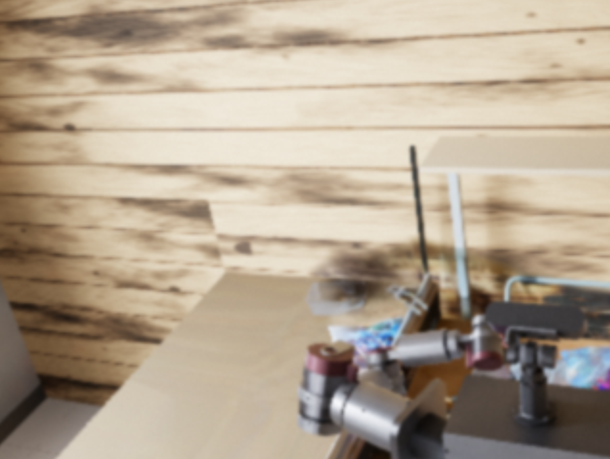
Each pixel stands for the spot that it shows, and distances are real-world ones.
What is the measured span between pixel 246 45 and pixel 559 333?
60.20 inches

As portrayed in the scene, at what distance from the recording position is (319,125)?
8.461ft

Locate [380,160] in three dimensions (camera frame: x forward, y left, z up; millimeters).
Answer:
(2551, -230, 210)

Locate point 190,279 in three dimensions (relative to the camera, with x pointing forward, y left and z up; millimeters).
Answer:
(3118, 421, -183)

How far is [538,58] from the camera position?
7.251 ft

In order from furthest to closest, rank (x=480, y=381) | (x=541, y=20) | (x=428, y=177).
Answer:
(x=428, y=177) → (x=541, y=20) → (x=480, y=381)

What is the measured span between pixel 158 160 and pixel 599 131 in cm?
145.1

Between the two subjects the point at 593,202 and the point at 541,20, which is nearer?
the point at 541,20

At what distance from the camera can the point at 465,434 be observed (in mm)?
1373

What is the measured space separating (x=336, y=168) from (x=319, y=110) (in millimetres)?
193

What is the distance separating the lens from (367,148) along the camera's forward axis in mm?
2550

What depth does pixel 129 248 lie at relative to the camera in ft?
10.40

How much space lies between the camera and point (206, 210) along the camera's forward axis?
2925 mm

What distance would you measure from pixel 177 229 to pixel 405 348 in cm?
136.5

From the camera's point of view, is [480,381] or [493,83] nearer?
[480,381]

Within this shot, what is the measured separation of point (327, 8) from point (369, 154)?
0.45 m

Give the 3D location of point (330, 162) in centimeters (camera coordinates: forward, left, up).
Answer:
(262.6, -8.1, 21.0)

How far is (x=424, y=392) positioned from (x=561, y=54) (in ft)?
3.60

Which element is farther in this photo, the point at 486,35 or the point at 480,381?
the point at 486,35

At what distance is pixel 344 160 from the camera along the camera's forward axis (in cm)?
260.3

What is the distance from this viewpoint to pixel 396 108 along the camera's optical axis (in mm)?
2446

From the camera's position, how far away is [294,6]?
2.42 m

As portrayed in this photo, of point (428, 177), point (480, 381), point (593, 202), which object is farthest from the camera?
point (428, 177)
